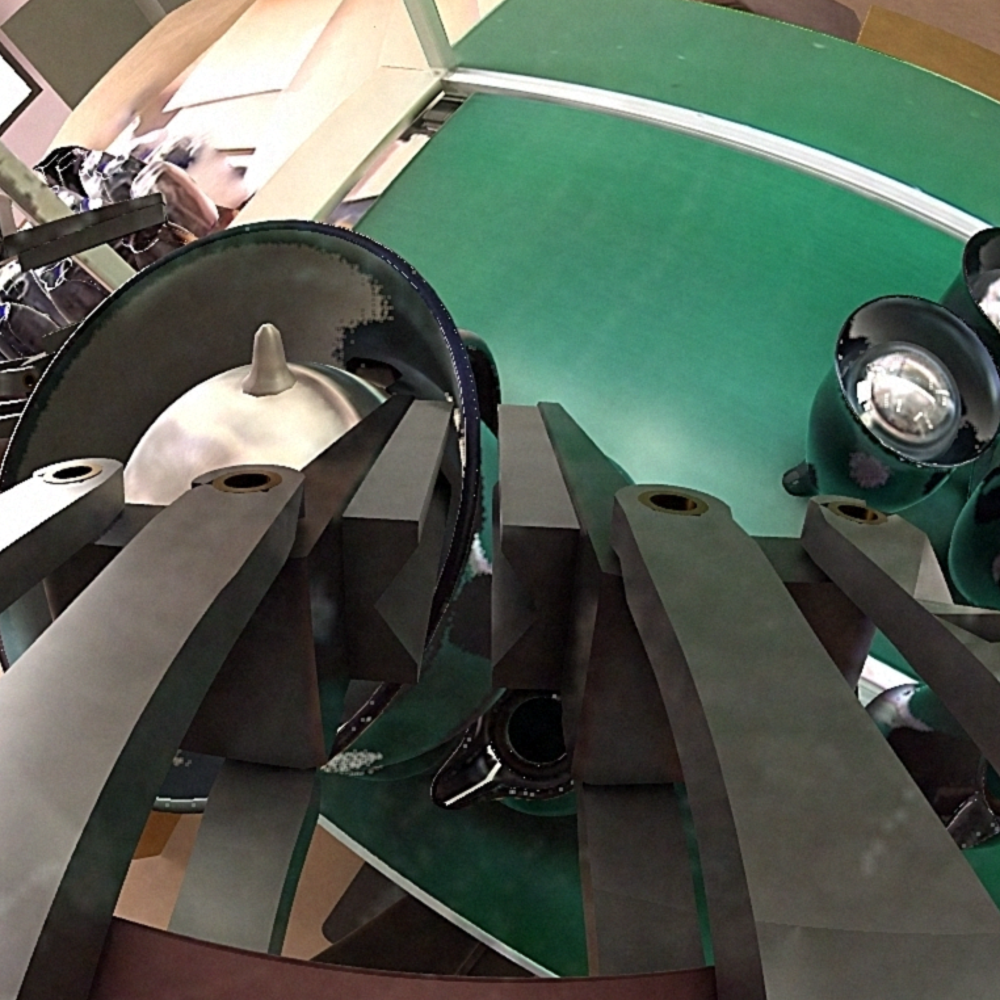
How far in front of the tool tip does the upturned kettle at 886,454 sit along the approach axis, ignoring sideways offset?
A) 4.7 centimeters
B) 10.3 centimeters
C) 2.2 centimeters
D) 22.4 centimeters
D) 22.4 centimeters
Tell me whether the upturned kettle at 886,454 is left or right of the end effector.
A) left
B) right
B) right
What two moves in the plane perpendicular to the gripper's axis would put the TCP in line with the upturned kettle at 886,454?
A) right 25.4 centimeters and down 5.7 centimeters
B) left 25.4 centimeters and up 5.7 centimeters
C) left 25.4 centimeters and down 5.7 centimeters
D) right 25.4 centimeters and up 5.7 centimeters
A) right 25.4 centimeters and down 5.7 centimeters
